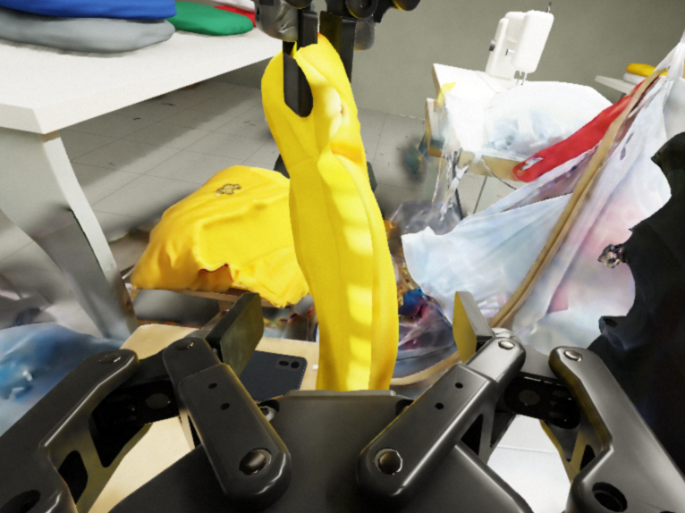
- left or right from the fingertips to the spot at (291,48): Left
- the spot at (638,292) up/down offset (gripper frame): Down 5 centimeters
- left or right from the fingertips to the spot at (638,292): Right
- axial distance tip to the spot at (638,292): 11 centimeters
